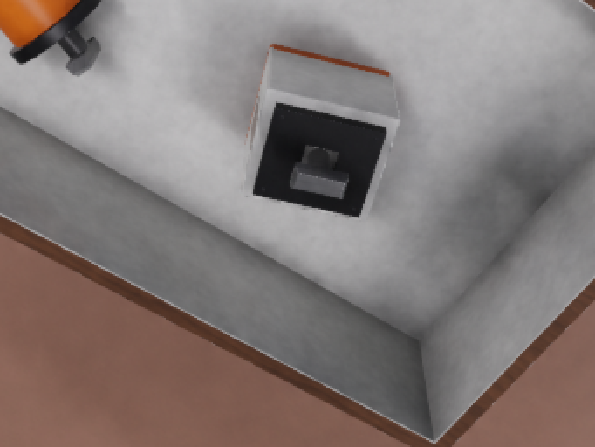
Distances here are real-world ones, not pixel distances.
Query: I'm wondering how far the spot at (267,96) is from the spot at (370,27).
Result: 56 millimetres
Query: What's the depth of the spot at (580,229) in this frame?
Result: 385 millimetres
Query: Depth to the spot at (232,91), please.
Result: 394 millimetres
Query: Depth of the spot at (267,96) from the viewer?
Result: 350 millimetres
